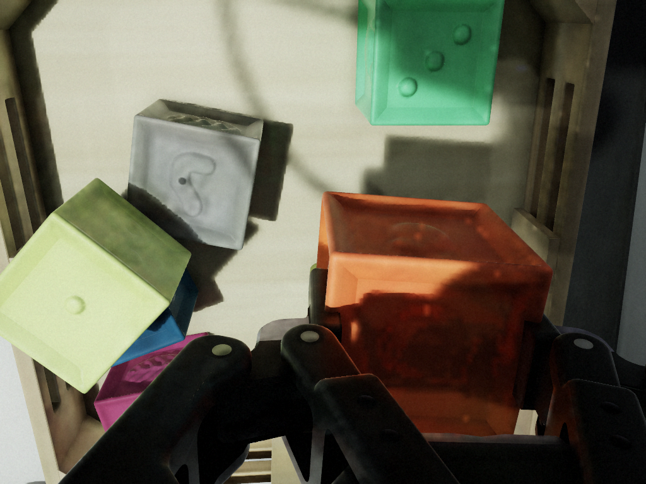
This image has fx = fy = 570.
fingertips to the light green cube @ (x=64, y=278), forward component along the gripper's pointing direction only?
A. 0.4 inches B. 0.9 inches C. 1.7 inches D. 0.2 inches
C.
Fingertips to the grey block @ (x=175, y=178): how far?
A. 7.2 inches B. 10.2 inches C. 14.4 inches D. 5.1 inches
D.
left or right of the gripper, the light green cube @ (x=64, y=278)?
A. right B. left
B.
